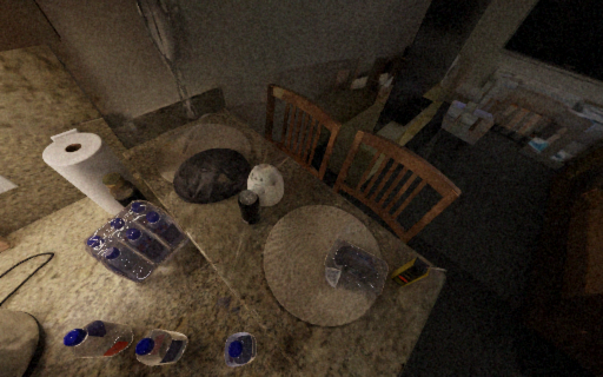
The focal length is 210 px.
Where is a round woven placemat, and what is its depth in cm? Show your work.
Pixel: (304, 245)
Edges: (323, 204), (323, 326)
Size in the image = 326 - 204 = 122 px
Actual size ≈ 37.1 cm
Depth = focal length · actual size / size in the image = 210 · 37.1 / 122 = 63.9 cm
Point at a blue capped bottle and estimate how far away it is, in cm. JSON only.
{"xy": [99, 335], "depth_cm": 49.5}
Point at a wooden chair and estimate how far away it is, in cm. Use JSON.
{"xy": [285, 94], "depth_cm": 108.7}
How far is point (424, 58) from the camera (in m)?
1.500
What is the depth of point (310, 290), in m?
0.606
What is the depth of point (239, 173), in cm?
80.5
